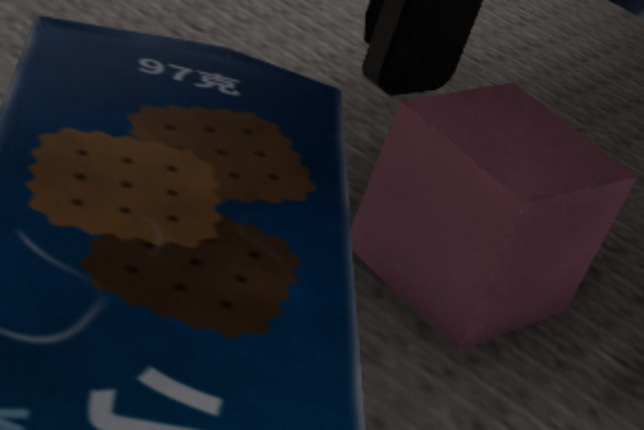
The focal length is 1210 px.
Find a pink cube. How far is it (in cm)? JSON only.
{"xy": [534, 200], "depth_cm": 21.5}
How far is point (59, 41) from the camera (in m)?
0.192
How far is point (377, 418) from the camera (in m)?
0.208
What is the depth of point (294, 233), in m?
0.168
